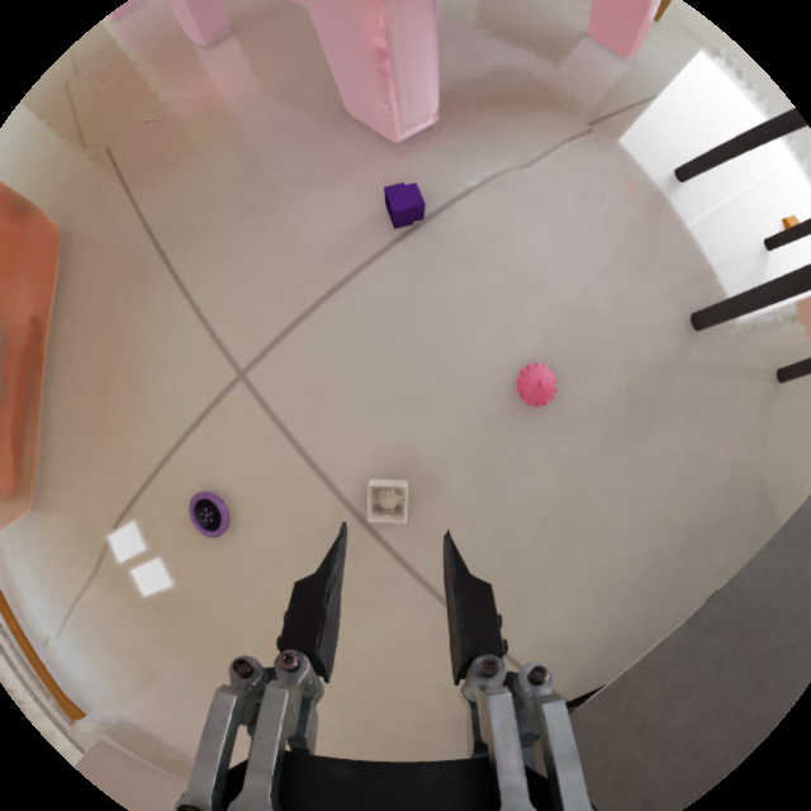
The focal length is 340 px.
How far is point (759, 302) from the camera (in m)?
0.13
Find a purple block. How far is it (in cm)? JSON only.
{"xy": [413, 207], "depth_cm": 17.6}
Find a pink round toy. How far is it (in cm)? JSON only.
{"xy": [536, 390], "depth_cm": 18.6}
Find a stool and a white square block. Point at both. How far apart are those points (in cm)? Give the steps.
Stool: at (692, 165), depth ≈ 17.2 cm
White square block: at (390, 497), depth ≈ 18.2 cm
Difference in the image plane ≈ 38.3 cm
Depth difference = 18.2 - 17.2 = 1.0 cm
Distance = √(difference in the image plane² + depth difference²) = √(38.3² + 1.0²) = 38.3 cm
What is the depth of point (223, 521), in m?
0.19
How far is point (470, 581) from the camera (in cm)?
9.8
